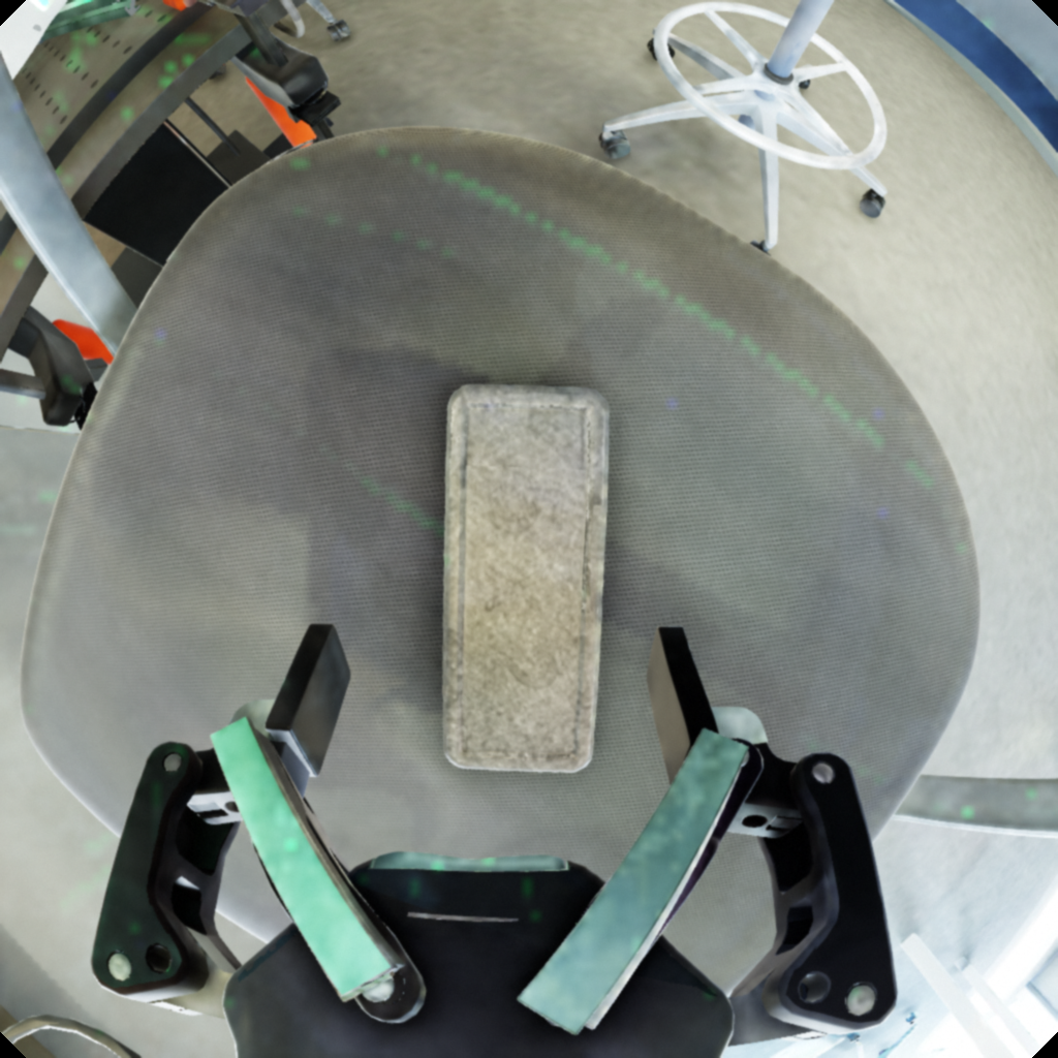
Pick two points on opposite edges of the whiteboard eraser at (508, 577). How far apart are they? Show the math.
Actual size ≈ 5.0 cm
Endpoints: (444, 576), (603, 580)
Apparent size = √((603 - 444)² + (580 - 576)²) = 159 px
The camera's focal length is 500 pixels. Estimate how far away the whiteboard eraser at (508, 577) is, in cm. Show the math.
Distance = focal length × actual size / apparent size = 500 × 5.0 / 159 = 15.7 cm
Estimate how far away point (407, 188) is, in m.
0.179
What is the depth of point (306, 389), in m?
0.179
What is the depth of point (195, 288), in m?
0.169
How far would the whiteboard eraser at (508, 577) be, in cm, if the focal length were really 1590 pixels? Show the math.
Distance = focal length × actual size / apparent size = 1590 × 5.0 / 159 = 50.0 cm
